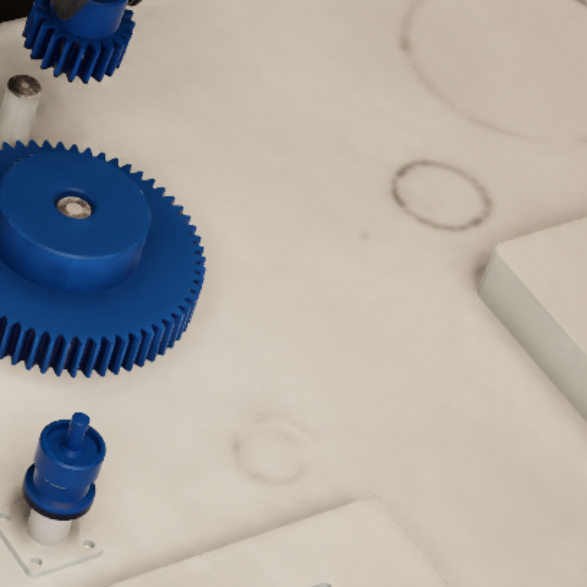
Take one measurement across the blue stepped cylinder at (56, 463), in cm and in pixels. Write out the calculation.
True span ~ 1.3 cm
Edge pixels: (33, 457), (99, 474)
Span in pixels = sqrt((99 - 33)**2 + (474 - 457)**2) = 68 px
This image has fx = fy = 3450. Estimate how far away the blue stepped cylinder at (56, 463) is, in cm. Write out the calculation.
Distance = focal length * true span / span in pixels = 3450 * 1.3 / 68 = 66.0 cm
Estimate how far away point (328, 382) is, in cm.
73.7
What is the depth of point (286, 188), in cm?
78.1
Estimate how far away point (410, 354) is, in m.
0.750
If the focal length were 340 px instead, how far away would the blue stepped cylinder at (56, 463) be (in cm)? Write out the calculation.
Distance = focal length * true span / span in pixels = 340 * 1.3 / 68 = 6.5 cm
